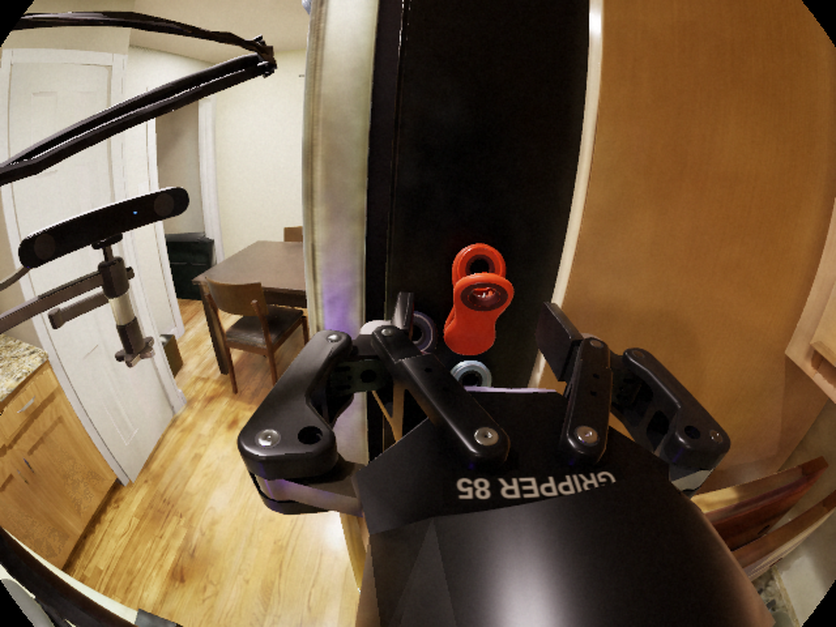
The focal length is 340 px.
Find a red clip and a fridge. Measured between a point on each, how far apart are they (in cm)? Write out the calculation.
Red clip: pixel (477, 306), depth ~ 18.9 cm
Fridge: pixel (329, 179), depth ~ 19.3 cm
Offset in the image plane ~ 11.7 cm
Depth offset = 19.3 - 18.9 = 0.4 cm
Straight-line distance = sqrt(offset in the image plane**2 + depth offset**2) = sqrt(11.7**2 + 0.4**2) = 11.7 cm
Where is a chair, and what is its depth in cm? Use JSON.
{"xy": [271, 328], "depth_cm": 192.7}
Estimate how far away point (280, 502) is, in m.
0.073
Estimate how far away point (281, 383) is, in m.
0.088
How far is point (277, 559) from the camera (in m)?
1.101
